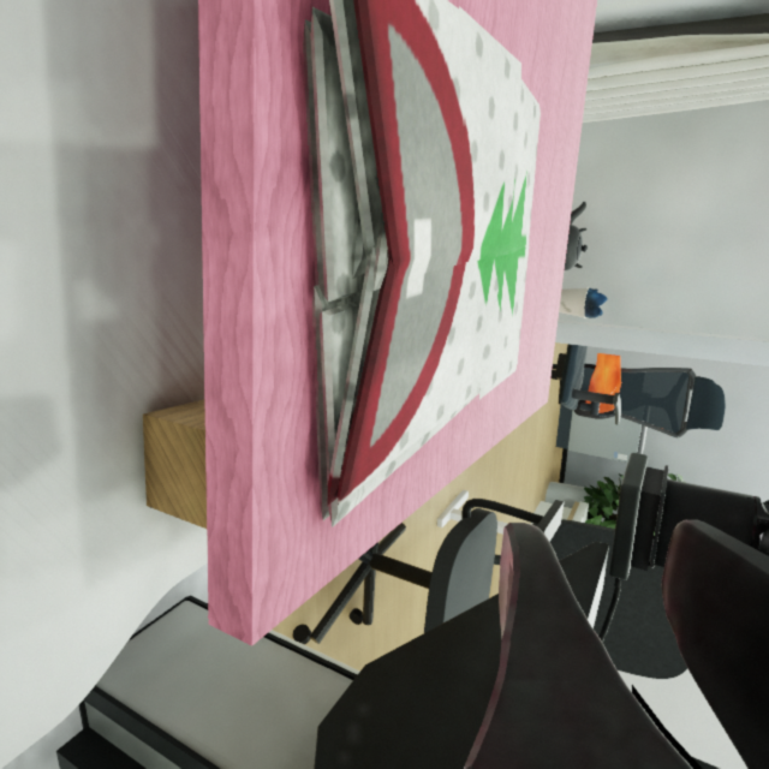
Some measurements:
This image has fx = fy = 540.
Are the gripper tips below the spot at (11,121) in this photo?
yes
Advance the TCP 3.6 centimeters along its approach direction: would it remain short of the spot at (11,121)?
yes
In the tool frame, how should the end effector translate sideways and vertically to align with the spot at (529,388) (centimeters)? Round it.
right by 7 centimeters, down by 8 centimeters
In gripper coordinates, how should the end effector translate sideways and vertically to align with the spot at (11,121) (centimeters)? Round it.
left by 16 centimeters, up by 9 centimeters
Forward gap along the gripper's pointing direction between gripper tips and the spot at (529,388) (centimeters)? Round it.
34 centimeters
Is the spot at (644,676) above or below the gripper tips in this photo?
below
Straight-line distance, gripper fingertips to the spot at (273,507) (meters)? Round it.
0.10 meters
